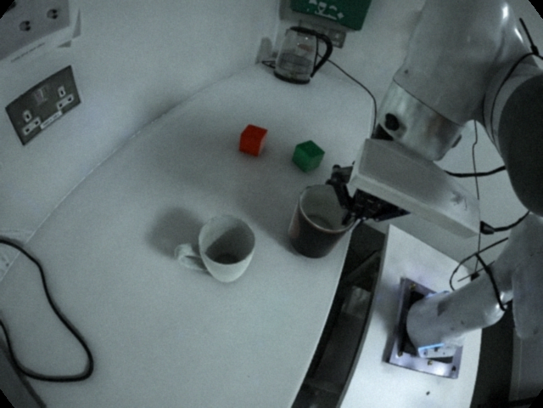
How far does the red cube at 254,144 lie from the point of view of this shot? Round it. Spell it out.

forty-nine centimetres

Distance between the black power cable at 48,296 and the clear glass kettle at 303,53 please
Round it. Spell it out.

one hundred three centimetres

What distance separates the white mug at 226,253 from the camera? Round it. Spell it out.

thirty-five centimetres

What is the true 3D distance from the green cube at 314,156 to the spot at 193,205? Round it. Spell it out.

twenty-seven centimetres

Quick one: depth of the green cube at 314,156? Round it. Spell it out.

forty-eight centimetres

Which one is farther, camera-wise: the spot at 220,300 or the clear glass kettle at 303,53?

the clear glass kettle at 303,53

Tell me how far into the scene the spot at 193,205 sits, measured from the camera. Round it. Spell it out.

forty-one centimetres

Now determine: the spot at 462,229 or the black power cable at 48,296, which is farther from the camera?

the black power cable at 48,296

